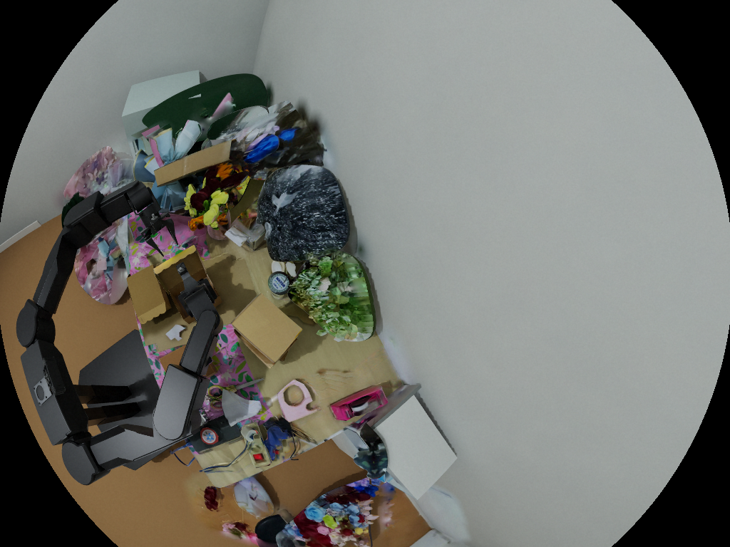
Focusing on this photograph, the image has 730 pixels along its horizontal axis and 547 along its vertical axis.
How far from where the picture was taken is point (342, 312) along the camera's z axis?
74.1cm

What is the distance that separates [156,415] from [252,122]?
1018 millimetres

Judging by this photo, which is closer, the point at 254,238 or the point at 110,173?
the point at 254,238

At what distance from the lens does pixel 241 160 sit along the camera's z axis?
0.754 m

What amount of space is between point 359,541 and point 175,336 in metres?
1.416

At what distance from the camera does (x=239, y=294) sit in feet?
2.563

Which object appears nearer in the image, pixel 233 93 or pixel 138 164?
pixel 138 164

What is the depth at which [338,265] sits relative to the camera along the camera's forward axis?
0.758 meters

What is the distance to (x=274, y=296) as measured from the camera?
0.809m

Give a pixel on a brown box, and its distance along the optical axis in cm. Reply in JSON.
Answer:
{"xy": [256, 325], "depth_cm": 57.6}

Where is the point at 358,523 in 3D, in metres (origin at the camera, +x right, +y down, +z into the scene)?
(-0.036, 1.331, 0.885)

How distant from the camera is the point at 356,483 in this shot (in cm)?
108.9

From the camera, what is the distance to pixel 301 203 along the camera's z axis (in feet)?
2.277

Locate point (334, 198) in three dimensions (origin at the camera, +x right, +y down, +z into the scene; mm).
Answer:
(-91, -225, 734)

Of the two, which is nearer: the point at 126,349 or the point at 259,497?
the point at 126,349

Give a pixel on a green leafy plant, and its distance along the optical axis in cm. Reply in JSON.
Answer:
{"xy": [348, 293], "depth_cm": 74.5}

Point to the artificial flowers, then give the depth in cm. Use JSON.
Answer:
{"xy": [214, 170], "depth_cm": 67.5}

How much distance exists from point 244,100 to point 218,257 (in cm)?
89.0

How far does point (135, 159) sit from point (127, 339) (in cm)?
88.9

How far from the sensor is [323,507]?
959mm
